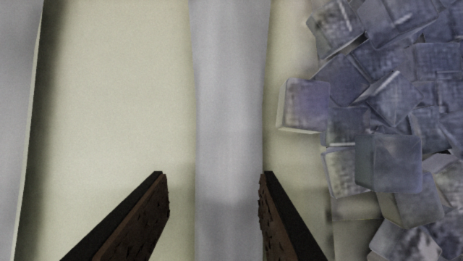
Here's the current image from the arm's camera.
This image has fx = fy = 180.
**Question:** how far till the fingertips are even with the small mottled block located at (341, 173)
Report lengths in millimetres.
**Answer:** Approx. 21 millimetres.

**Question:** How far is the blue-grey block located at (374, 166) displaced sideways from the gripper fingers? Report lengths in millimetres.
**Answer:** Right by 87 millimetres.

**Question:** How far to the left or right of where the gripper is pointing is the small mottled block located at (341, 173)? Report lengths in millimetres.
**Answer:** Right by 77 millimetres.

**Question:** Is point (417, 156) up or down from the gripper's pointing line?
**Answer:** Up.

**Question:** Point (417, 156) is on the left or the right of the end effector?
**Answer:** Right.

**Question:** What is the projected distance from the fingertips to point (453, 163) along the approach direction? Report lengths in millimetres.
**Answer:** Approx. 23 millimetres.

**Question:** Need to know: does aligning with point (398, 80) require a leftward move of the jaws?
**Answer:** No.

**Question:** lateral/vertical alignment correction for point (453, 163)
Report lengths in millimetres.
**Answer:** Right by 147 millimetres and up by 7 millimetres.

